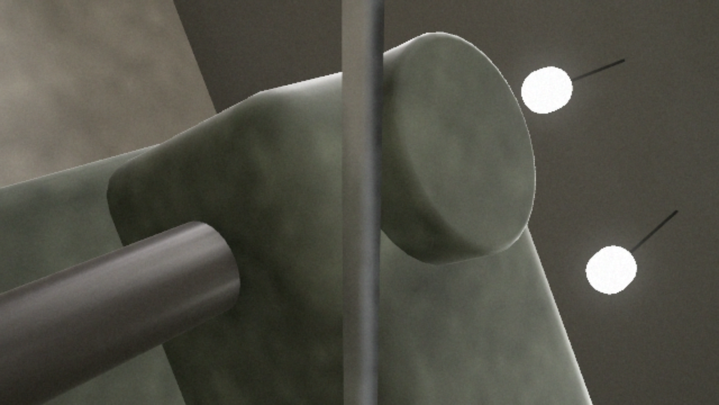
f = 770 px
(1) How far is the machine component at (192, 269) from where the picture was taken in feet? Number only.
Solution: 2
(2) Give me the depth of pixel (607, 56). Report lengths in feet. Number only.
Solution: 6
(3) What's the straight distance from the machine component at (192, 269) over to pixel (640, 10) in feet? Number only.
Solution: 5
